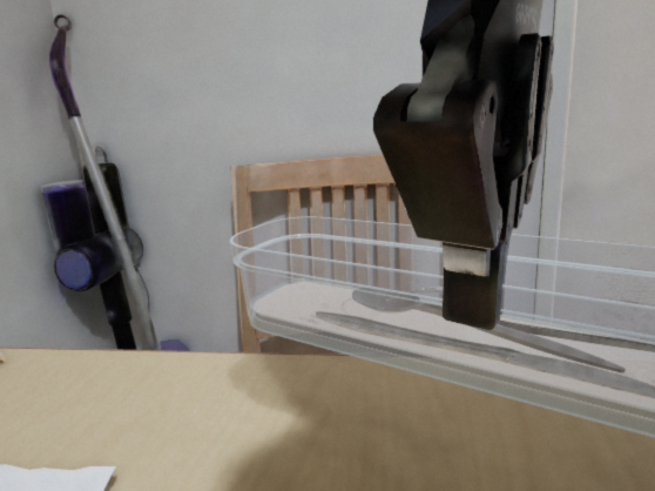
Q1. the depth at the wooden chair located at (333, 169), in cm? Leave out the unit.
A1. 95.4

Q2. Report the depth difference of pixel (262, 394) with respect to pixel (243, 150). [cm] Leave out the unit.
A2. -67.1

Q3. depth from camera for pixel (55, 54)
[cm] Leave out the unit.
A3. 89.5

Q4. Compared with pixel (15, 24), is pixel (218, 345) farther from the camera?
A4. Yes

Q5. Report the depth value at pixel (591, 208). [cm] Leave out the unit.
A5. 107.4

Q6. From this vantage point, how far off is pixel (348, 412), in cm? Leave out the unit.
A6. 30.4

